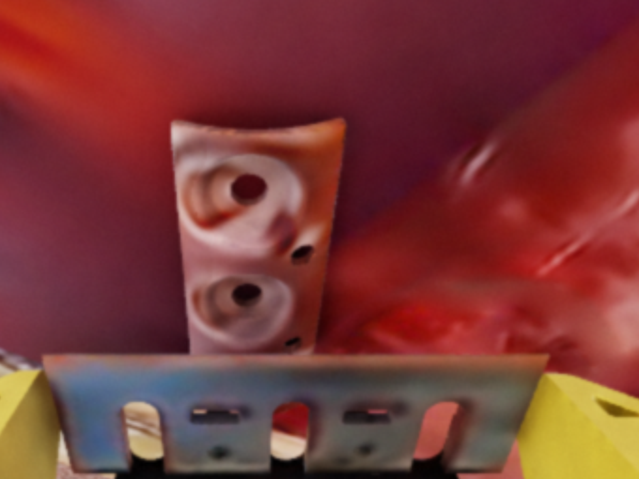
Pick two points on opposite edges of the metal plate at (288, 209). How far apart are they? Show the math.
Physical size ≈ 2.9 cm
Edge pixels: (180, 236), (330, 236)
Apparent size = 330 - 180 = 150 px
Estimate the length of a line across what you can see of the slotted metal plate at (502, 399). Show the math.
Physical size ≈ 8.1 cm
Edge pixels: (58, 420), (522, 420)
Apparent size = 522 - 58 = 464 px
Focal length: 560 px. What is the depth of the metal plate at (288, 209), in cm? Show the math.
Depth = focal length * physical size / apparent size = 560 * 2.9 / 150 = 10.8 cm
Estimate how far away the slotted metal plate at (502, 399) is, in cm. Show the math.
Depth = focal length * physical size / apparent size = 560 * 8.1 / 464 = 9.8 cm
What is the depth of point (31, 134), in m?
0.096
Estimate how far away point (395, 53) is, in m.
0.089
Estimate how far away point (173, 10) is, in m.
0.083
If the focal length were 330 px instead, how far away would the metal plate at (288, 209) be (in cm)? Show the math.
Depth = focal length * physical size / apparent size = 330 * 2.9 / 150 = 6.4 cm
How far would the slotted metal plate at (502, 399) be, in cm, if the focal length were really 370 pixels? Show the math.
Depth = focal length * physical size / apparent size = 370 * 8.1 / 464 = 6.5 cm
